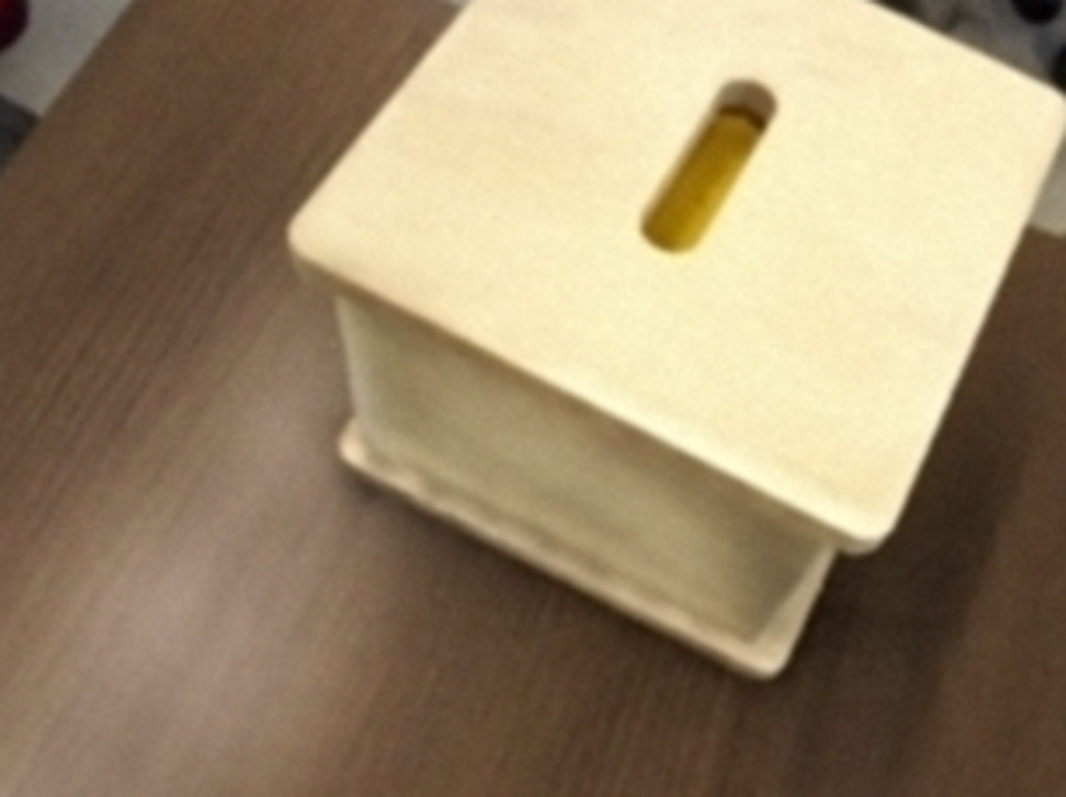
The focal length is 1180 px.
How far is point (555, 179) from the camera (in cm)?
27.9
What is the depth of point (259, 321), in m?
0.375
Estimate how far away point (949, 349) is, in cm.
27.7
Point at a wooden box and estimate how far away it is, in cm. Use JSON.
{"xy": [747, 342], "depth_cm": 26.9}
